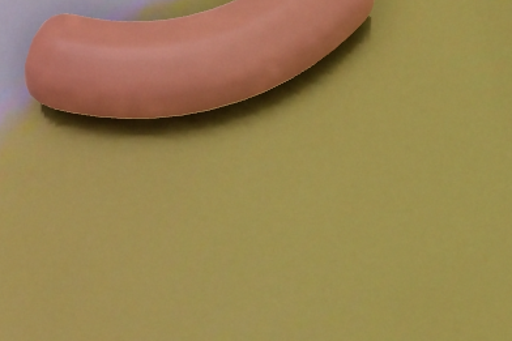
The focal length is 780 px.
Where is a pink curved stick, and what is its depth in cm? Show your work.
Position in the image: (103, 75)
Endpoints: (26, 86), (372, 9)
Size in pixels = √((372 − 26)² + (86 − 9)²) = 354 px
Real size ≈ 6.8 cm
Distance = focal length × real size / size in pixels = 780 × 6.8 / 354 = 15.0 cm
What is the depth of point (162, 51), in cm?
14.1
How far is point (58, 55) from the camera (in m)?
0.141
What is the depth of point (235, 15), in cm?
14.4
